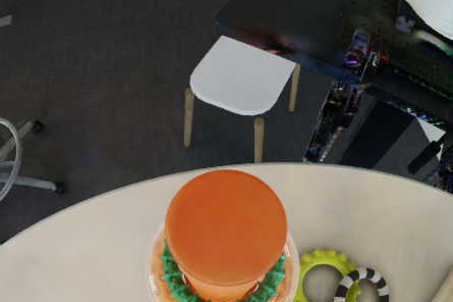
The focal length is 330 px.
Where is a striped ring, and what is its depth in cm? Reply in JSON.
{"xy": [384, 296], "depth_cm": 24.6}
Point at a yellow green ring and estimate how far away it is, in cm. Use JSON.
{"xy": [319, 254], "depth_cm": 26.8}
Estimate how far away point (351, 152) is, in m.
0.74
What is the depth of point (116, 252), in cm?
28.0
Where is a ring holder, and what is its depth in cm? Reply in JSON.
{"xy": [223, 259], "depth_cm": 9.6}
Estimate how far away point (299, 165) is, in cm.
32.8
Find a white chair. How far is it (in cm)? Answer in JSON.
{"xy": [256, 71], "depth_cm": 121.4}
